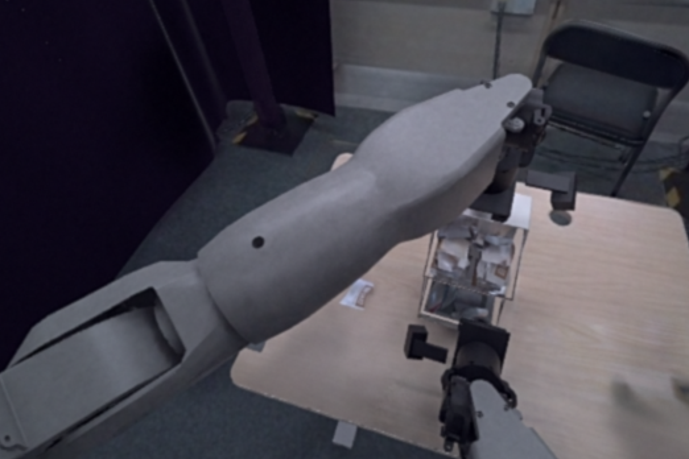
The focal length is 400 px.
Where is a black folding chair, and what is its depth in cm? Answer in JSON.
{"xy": [593, 102], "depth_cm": 156.2}
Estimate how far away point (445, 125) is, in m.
0.36
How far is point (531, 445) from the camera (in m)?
0.38
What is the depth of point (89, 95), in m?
1.33
